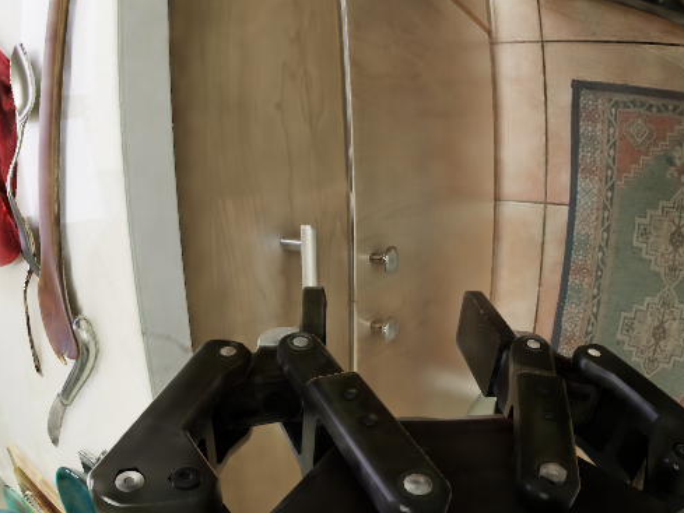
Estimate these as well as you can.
Seen from the camera, the brown wooden spatula at pixel (49, 218) lies at a depth of 10.3 inches.
Relative to the camera, the cabinet door at pixel (431, 200) sits at a depth of 24.8 inches.
From the camera's viewpoint, the closer of the wooden board at pixel (46, 488) and the silver spoon at pixel (25, 77) is the silver spoon.
Measured from the camera, the spot at (286, 380) is 4.5 inches away.
Looking through the camera, the spot at (21, 287) is about 13.6 inches away.
A straight line from the brown wooden spatula at pixel (49, 218) to the wooden board at pixel (46, 488) would be 15.1 inches long.
